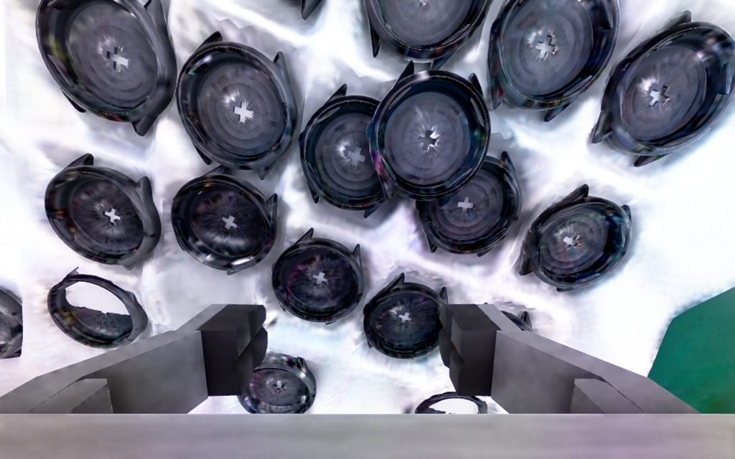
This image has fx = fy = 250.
1. Okay, the black component @ column 430, row 176 versus the point at column 394, row 386: which one's closer to the camera?
A) the point at column 394, row 386
B) the black component @ column 430, row 176
B
2. what is distance between the point at column 526, row 129 and the point at column 296, row 219
A) 4 in
B) 9 in
A
3. Measure the straight-line distance from the point at column 263, row 277 to the black component @ column 430, row 176.
A) 4 in
B) 2 in
C) 1 in
A
4. Where along the depth axis is the point at column 302, row 370, counting from the camera?
A) 6 in
B) 12 in
A
5. Please report the distance between the lens and the point at column 542, row 195.
A) 4 in
B) 3 in
C) 7 in
A
